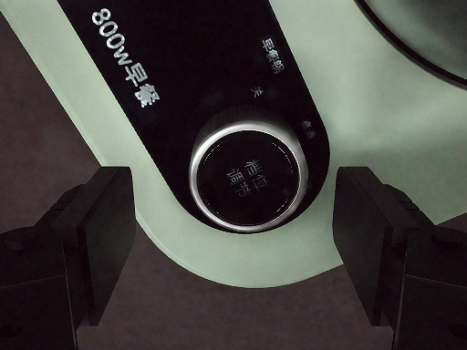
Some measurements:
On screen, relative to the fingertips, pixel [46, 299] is lower.
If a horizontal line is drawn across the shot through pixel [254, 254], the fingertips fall above it.
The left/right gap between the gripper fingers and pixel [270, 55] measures 1cm to the right.
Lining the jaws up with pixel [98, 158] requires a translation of 4cm to the left and 0cm up.
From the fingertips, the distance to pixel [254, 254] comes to 4cm.
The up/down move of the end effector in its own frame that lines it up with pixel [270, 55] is 4cm up.
